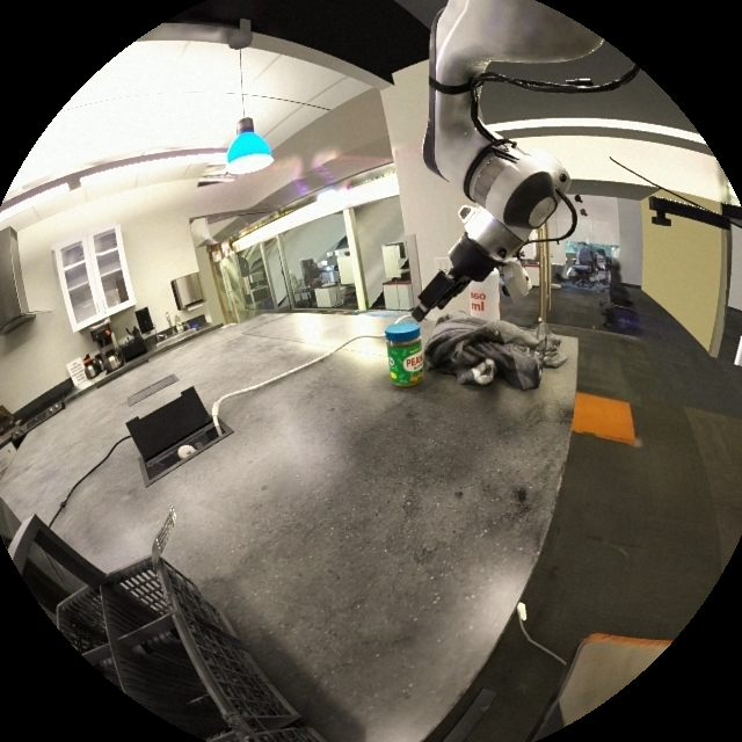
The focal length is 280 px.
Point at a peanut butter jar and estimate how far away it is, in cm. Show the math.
Pixel: (409, 351)
Edge pixels: (388, 365), (423, 361)
Apparent size = √((423 − 388)² + (365 − 361)²) = 35 px
Physical size ≈ 7.2 cm
Distance = focal length × physical size ÷ apparent size = 280 × 7.2 ÷ 35 = 57.6 cm
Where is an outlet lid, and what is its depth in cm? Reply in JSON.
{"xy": [186, 416], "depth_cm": 55.2}
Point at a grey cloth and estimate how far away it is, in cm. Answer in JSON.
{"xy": [473, 336], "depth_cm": 54.2}
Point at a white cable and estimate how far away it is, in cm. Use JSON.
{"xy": [215, 407], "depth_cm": 57.3}
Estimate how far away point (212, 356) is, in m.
1.075
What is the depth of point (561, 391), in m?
0.477
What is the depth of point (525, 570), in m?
0.204
